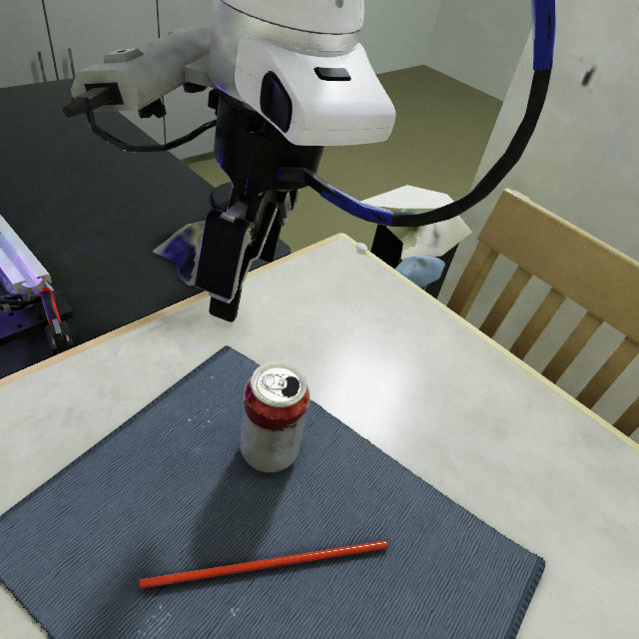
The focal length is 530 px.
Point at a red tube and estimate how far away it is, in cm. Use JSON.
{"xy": [205, 572], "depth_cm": 47.2}
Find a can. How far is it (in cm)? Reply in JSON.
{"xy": [287, 395], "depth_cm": 49.1}
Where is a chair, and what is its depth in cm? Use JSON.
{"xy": [521, 225], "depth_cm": 80.0}
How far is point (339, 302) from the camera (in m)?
0.78
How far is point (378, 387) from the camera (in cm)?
67.1
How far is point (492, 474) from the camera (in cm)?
60.2
